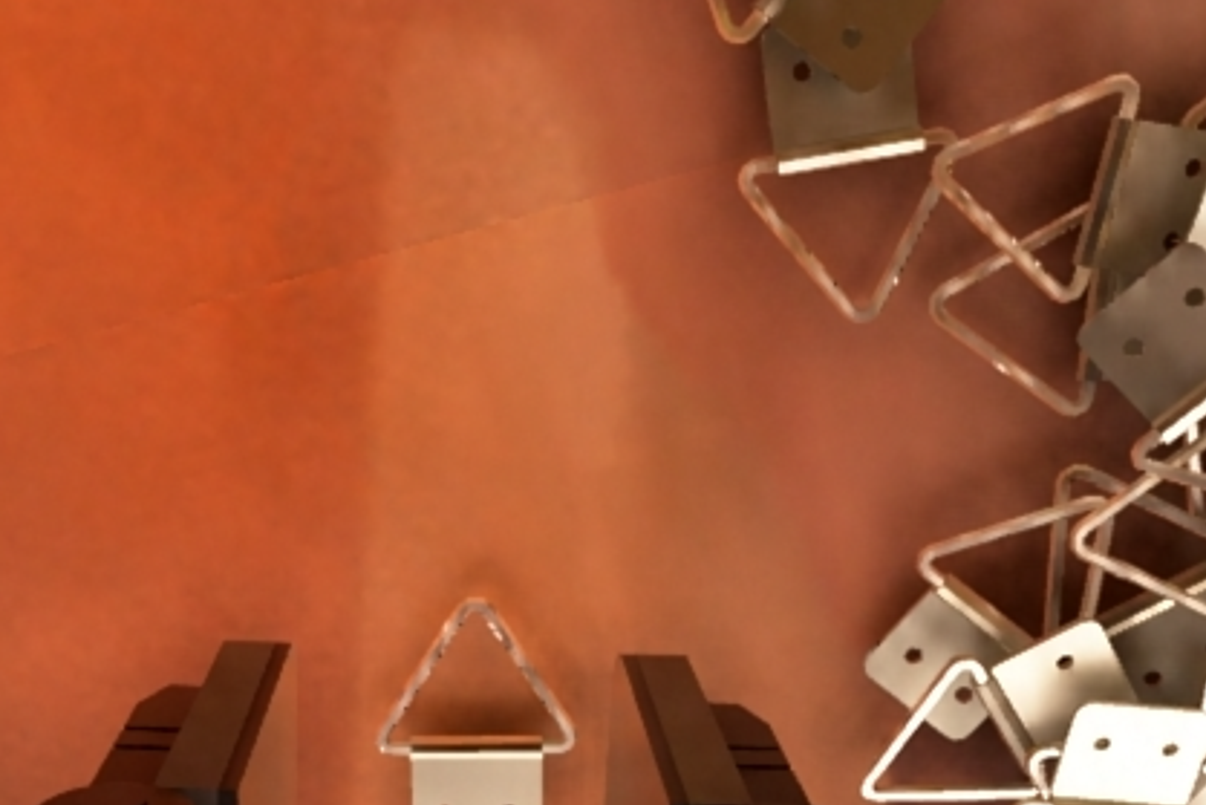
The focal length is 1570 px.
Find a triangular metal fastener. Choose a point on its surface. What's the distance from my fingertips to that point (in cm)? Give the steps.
Where the fingertips would meet: pixel (452, 761), depth: about 15.4 cm
Triangular metal fastener: pixel (442, 763), depth: about 17.4 cm
Ahead = object depth - fingertip depth = 17.4 - 15.4 = 2.0 cm
Right of the fingertips: about -0.2 cm
Down from the fingertips: about 0.3 cm
Straight-line distance = sqrt(ahead^2 + right^2 + down^2) = sqrt(2.0^2 + (-0.2)^2 + 0.3^2) = 2.0 cm
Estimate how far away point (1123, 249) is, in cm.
15.7
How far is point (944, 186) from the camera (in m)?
0.154
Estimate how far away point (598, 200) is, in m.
0.160
